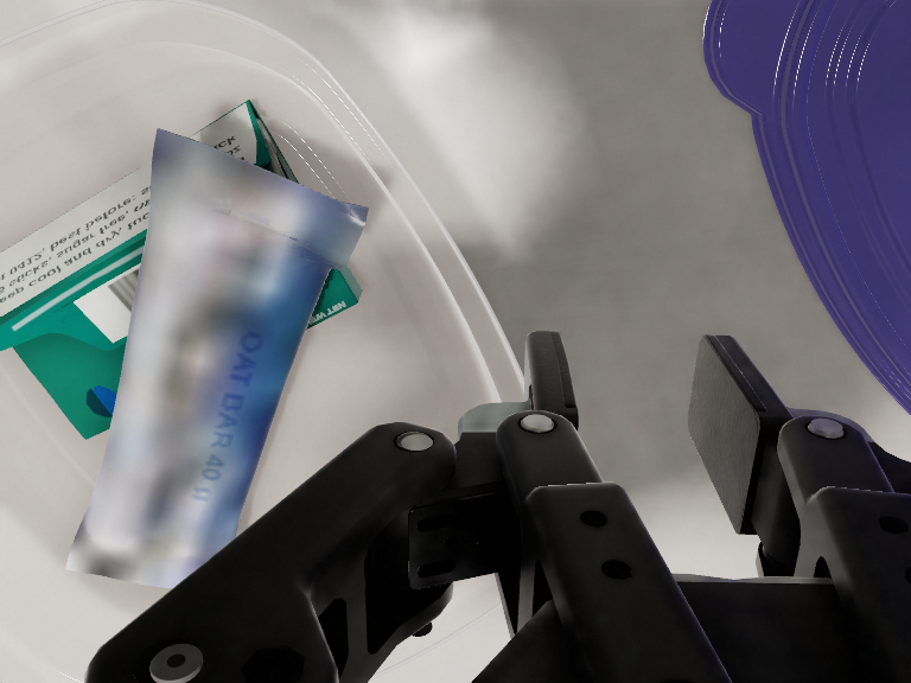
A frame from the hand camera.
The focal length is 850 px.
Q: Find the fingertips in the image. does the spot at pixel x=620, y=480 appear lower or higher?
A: Lower
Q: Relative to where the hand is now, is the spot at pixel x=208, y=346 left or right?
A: Left
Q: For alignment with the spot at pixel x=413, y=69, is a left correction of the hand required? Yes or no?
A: Yes
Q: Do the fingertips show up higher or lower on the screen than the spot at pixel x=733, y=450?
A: Higher
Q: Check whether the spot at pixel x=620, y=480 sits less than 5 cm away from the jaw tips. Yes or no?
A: No
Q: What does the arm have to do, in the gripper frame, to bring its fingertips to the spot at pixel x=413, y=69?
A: Left 4.6 cm / up 5.2 cm / forward 6.7 cm
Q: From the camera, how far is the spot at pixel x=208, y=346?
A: Roughly 20.6 cm
